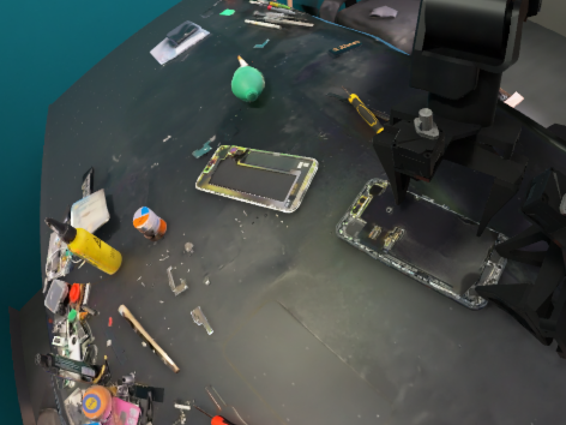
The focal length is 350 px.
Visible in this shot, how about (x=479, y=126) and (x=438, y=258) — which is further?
(x=438, y=258)

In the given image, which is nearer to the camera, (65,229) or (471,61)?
(471,61)

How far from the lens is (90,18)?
108.9cm

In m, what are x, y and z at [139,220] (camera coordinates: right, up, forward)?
(-0.185, -0.011, 0.425)

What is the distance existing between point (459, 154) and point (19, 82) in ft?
5.096

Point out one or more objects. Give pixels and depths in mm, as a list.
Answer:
- small grey box [62,303]: 440 mm
- phone screen assembly [270,168]: 434 mm
- yellow squeeze bottle [106,253]: 428 mm
- dark cylinder [70,365]: 329 mm

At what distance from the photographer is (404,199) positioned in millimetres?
336

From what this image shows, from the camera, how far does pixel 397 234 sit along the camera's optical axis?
1.062ft

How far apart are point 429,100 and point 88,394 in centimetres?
47.6

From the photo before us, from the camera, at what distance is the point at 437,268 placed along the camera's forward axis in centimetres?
29.1

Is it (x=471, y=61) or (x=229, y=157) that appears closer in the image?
(x=471, y=61)

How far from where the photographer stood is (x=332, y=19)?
4.223ft

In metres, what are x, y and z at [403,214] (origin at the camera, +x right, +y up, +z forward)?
(0.118, -0.002, 0.329)

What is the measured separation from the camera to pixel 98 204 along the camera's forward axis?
0.507 meters

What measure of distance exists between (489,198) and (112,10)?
1455 mm

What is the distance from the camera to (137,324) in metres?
0.384

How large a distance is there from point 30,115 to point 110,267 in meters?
1.230

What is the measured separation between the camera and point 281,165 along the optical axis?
43.0cm
